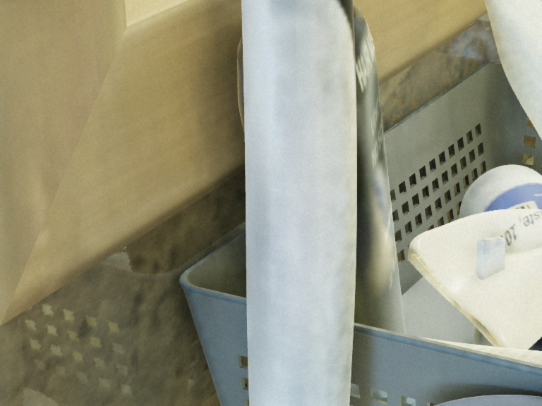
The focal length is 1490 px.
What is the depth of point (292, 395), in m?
0.363
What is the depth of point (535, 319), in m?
0.449
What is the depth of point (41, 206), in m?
0.360
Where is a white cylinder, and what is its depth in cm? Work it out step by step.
Location: (310, 36)
Edges: (245, 203), (357, 201)
Size in pixels = sqrt((357 - 245)^2 + (203 - 201)^2) = 112 px
Real size: about 2.6 cm
Distance from the camera = focal length * real size / size in pixels = 1490 * 2.6 / 112 = 34.6 cm
